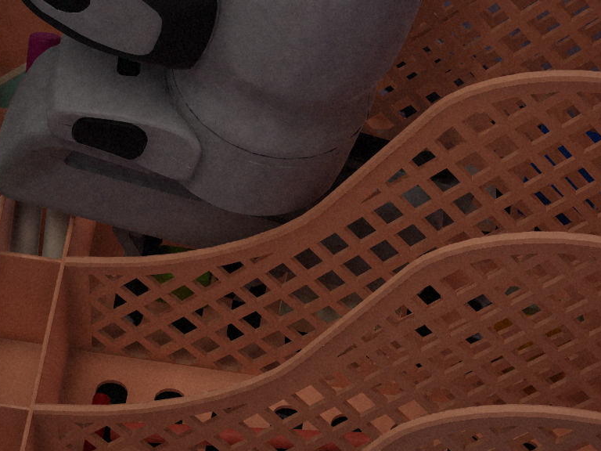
What's the camera's distance to pixel [306, 182]?
a. 1.3 metres
b. 0.6 metres
a
Pixel [240, 337] — depth?
a. 0.2 metres
b. 1.4 metres
c. 0.7 metres
d. 0.4 metres
b
Quick one: depth of pixel [340, 289]?
a. 3.1 metres
b. 1.4 metres
c. 2.1 metres
d. 4.7 metres
b
How far away from the viewer does pixel [363, 342] sit?
a. 0.5 metres
b. 1.3 metres
c. 0.8 metres
b
Checking: how far is pixel [589, 207] from my camera right now?
a. 0.6 metres
b. 0.3 metres
c. 1.3 metres
c
Please report the distance between the lens and pixel [54, 355].
a. 0.7 metres
b. 1.4 metres
c. 1.0 metres
b
